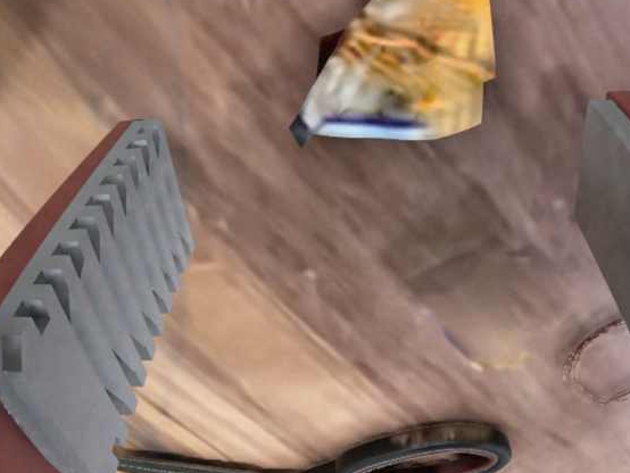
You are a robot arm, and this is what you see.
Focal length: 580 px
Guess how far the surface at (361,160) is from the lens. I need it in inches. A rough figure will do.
About 5 in

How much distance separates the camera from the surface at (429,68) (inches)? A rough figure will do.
About 4 in

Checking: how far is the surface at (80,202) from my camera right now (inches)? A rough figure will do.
About 2 in

